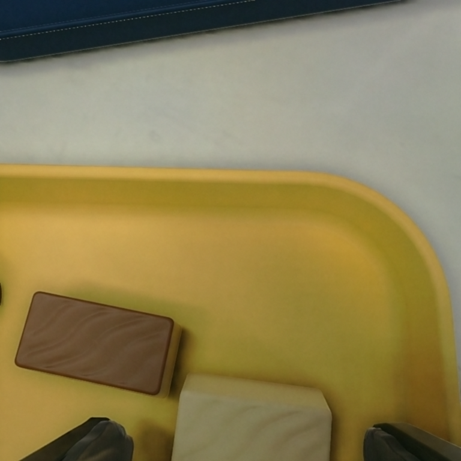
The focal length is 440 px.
Prompt: the brown rectangular chocolate at (149, 349) how wide
I need it in inches.
Response: ~0.7 inches

Prompt: Please estimate the real-world length of the brown rectangular chocolate at (149, 349), taking its longest visible dimension. I need it in inches.
Response: ~1.4 inches

